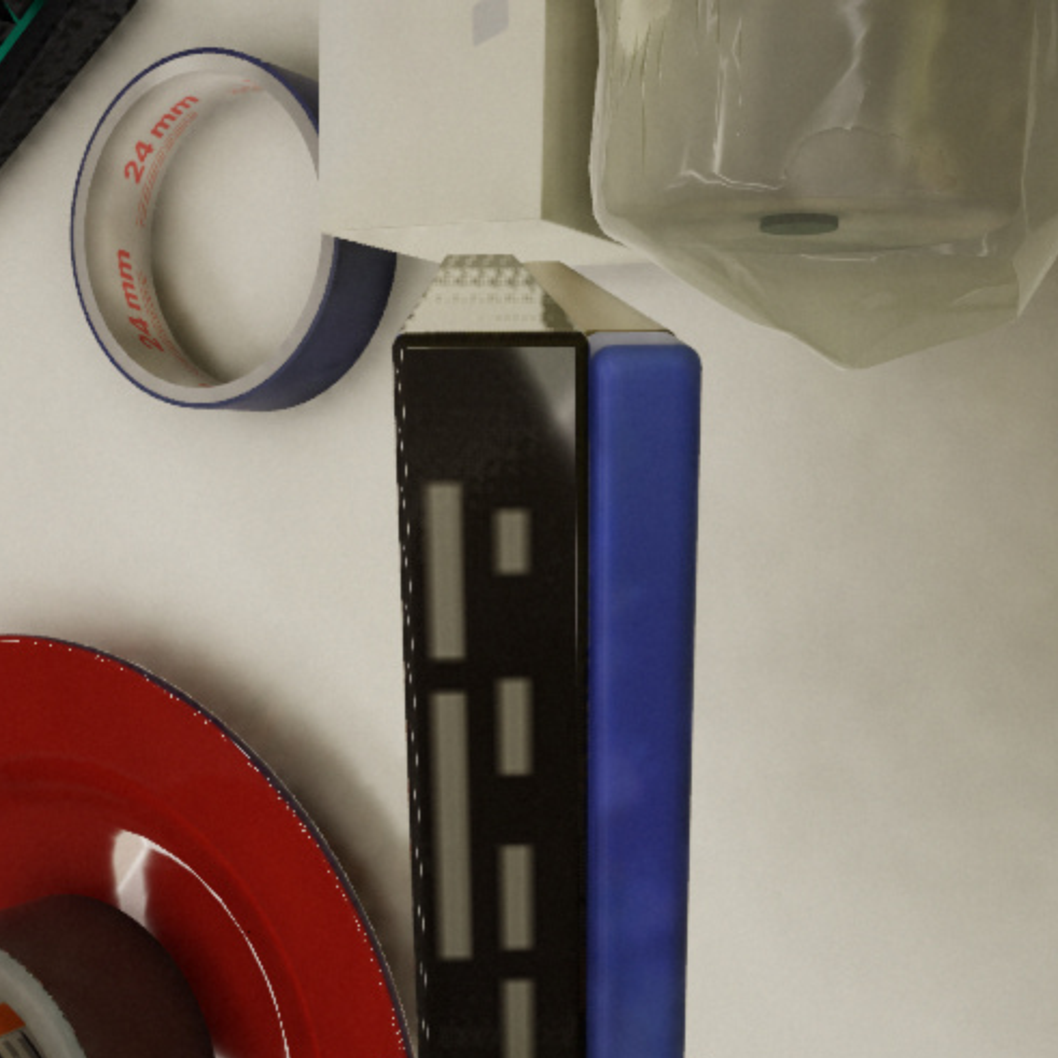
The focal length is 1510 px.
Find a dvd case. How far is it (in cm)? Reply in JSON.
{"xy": [557, 546], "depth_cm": 10.2}
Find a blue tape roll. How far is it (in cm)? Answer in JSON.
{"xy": [294, 373], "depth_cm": 37.4}
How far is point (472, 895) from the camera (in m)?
0.109
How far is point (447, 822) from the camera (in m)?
0.107
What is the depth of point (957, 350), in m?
0.315
